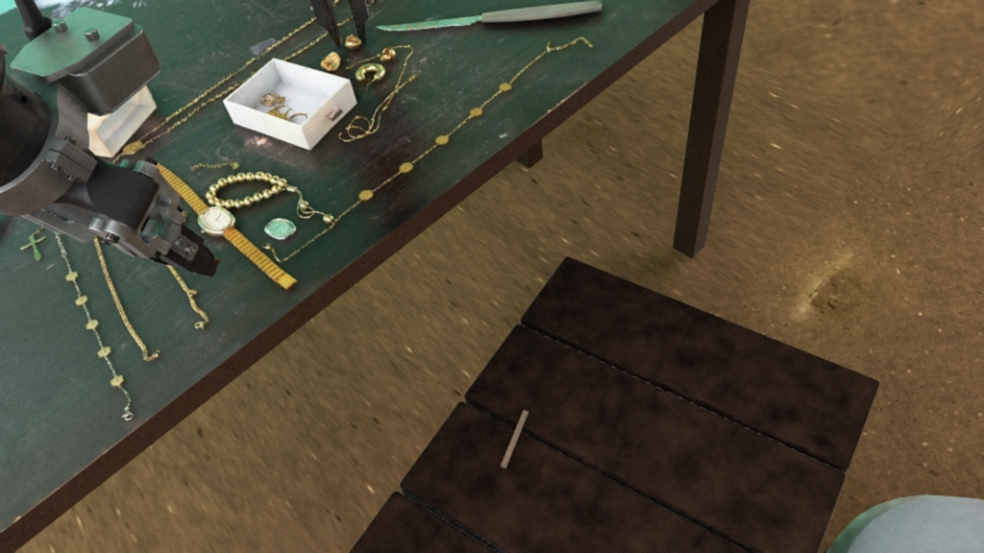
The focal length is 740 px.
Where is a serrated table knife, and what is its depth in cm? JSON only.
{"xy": [526, 12], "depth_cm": 67.5}
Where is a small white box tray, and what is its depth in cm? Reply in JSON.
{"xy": [317, 102], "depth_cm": 63.0}
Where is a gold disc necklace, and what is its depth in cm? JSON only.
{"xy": [478, 112], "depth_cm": 59.9}
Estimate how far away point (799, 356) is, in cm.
71.3
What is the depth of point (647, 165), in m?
1.529
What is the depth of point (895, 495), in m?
1.047
